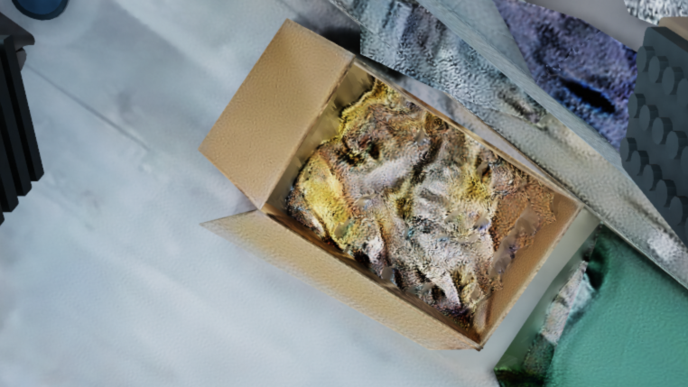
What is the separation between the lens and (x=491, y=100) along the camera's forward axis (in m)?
1.043

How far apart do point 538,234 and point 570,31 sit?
0.638 metres

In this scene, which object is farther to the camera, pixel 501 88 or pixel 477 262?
pixel 477 262

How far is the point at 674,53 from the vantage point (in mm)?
80

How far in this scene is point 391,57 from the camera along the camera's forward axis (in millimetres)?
1035

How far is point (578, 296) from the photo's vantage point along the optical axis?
1158 mm

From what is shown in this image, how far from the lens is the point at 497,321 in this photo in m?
1.102

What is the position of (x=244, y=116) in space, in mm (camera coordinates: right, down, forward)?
(-144, -110, 1020)

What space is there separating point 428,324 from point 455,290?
0.259 ft

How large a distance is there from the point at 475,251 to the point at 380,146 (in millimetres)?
228

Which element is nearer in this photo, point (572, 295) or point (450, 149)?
point (450, 149)

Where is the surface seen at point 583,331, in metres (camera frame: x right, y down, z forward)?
(0.398, 0.229, 1.175)

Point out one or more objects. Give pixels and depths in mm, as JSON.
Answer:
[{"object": "cardboard box", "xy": [426, 239], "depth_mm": 1085}]

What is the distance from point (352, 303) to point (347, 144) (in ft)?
0.814

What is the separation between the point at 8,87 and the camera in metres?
0.087

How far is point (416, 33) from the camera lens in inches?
39.99

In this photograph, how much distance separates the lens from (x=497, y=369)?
4.195 feet

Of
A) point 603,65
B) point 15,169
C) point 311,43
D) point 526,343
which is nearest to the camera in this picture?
point 15,169
